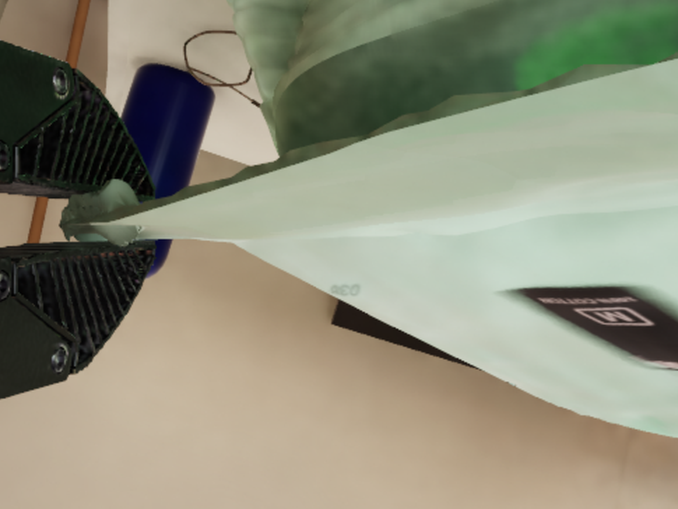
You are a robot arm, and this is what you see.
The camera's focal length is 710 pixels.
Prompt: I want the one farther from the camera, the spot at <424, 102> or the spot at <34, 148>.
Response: spot at <424, 102>

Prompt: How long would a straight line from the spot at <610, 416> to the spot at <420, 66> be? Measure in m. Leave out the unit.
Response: 0.333

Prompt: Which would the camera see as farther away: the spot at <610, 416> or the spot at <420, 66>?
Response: spot at <610, 416>

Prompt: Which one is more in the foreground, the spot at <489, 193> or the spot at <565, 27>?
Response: spot at <489, 193>

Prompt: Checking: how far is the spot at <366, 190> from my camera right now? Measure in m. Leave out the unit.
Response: 0.109

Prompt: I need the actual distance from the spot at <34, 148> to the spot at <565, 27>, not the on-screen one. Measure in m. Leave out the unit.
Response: 0.101

